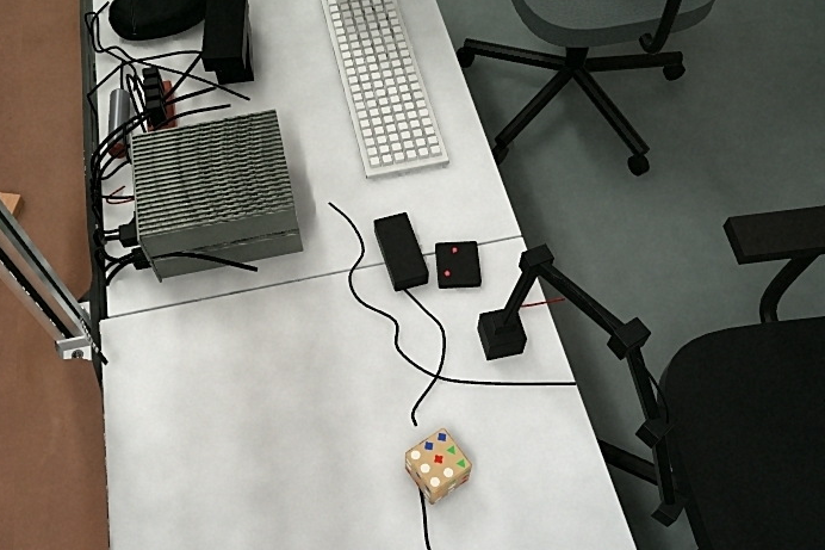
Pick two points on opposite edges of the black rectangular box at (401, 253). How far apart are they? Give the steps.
True span: about 11.2 cm
Edge pixels: (389, 216), (413, 287)
Span in pixels = sqrt((413 - 389)^2 + (287 - 216)^2) = 75 px
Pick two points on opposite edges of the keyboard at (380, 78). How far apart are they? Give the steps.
True span: about 13.0 cm
Edge pixels: (343, 88), (419, 68)
Span in pixels = sqrt((419 - 343)^2 + (88 - 68)^2) = 79 px
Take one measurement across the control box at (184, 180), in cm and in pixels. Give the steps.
True span: about 20.5 cm
Edge pixels: (174, 127), (202, 270)
Span in pixels = sqrt((202 - 174)^2 + (270 - 127)^2) = 146 px
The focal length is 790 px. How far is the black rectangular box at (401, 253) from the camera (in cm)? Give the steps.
Distance = focal length * true span / span in pixels = 790 * 11.2 / 75 = 118.0 cm
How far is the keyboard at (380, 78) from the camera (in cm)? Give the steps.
Distance = focal length * true span / span in pixels = 790 * 13.0 / 79 = 130.0 cm
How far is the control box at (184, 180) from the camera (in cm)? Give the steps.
Distance = focal length * true span / span in pixels = 790 * 20.5 / 146 = 110.9 cm
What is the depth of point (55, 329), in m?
1.03
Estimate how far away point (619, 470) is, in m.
1.71
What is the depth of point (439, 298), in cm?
110.5
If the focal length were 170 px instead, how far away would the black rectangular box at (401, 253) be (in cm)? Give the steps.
Distance = focal length * true span / span in pixels = 170 * 11.2 / 75 = 25.4 cm
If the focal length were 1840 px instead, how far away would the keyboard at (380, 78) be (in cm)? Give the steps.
Distance = focal length * true span / span in pixels = 1840 * 13.0 / 79 = 302.8 cm
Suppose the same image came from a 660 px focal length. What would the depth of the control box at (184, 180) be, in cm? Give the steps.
Distance = focal length * true span / span in pixels = 660 * 20.5 / 146 = 92.7 cm
